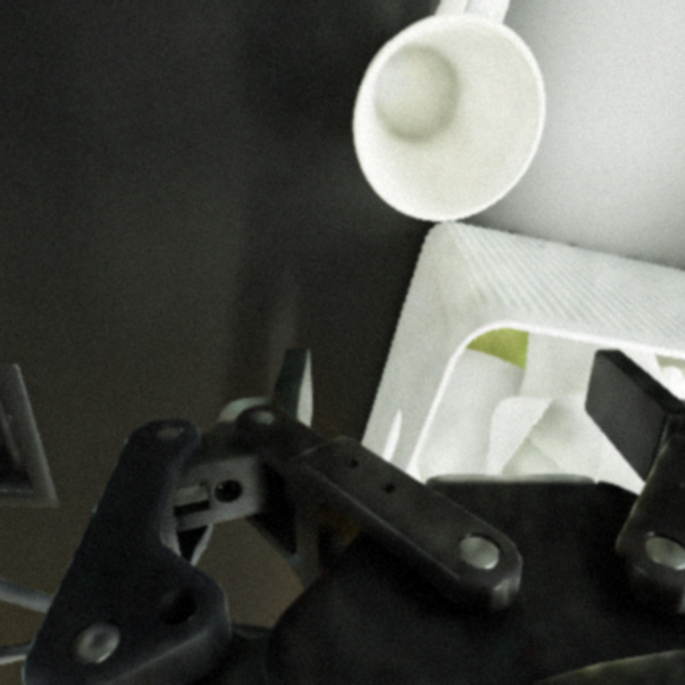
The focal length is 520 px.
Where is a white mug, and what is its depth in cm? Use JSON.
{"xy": [478, 135], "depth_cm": 28.4}
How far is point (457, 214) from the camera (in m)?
0.24
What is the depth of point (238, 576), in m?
0.56
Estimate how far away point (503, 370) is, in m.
0.33
